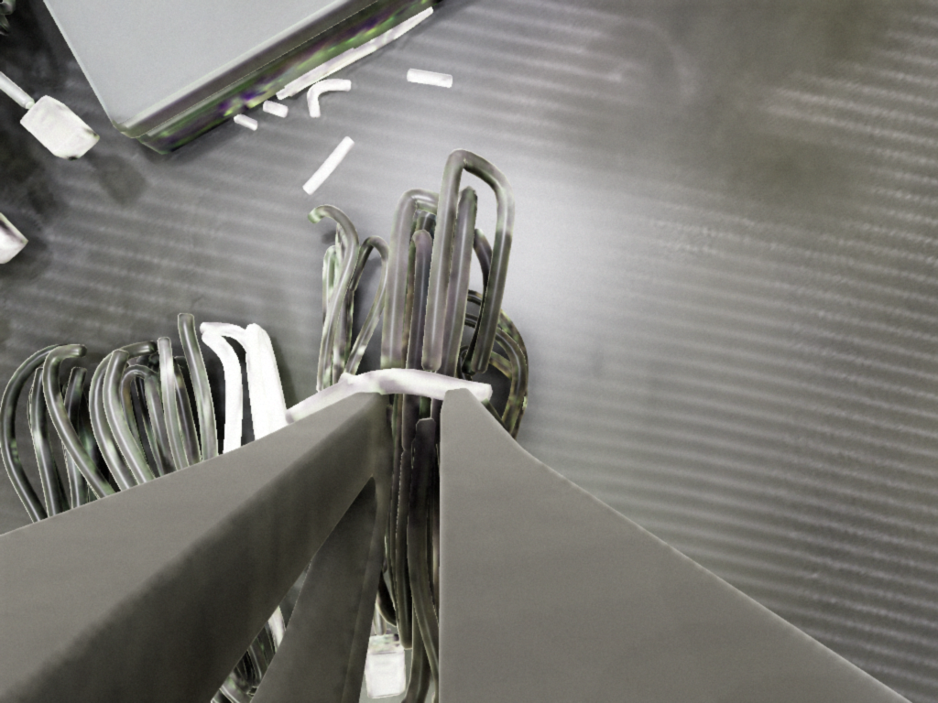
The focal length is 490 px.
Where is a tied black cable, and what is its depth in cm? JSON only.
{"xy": [336, 295], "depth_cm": 12.6}
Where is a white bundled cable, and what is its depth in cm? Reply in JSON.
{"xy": [257, 359], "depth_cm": 13.0}
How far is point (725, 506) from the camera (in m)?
0.152
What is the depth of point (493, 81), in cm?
14.8
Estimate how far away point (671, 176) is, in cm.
14.8
